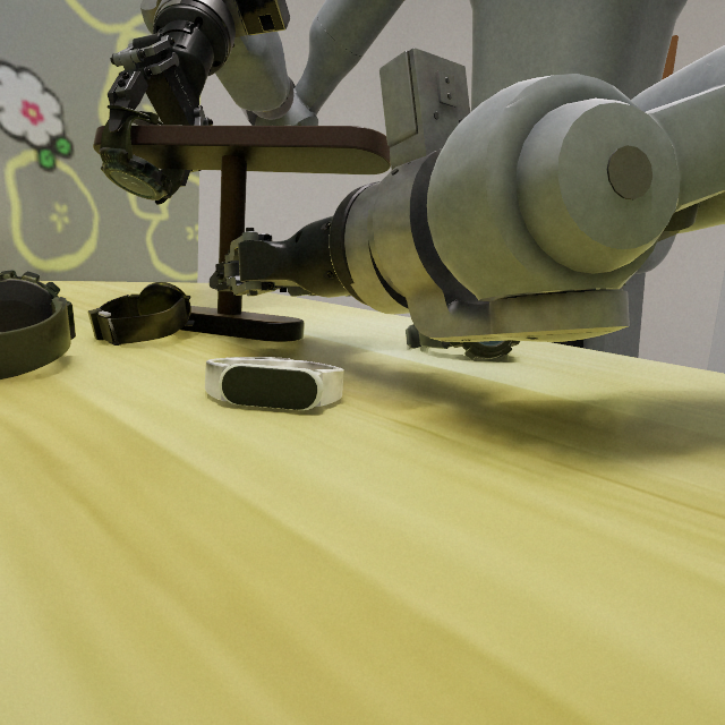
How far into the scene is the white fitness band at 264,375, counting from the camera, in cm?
Somewhere near 27.4 cm.
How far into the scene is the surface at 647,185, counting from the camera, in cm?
Somewhere near 22.0 cm.
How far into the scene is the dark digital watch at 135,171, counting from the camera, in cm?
Somewhere near 46.6 cm.
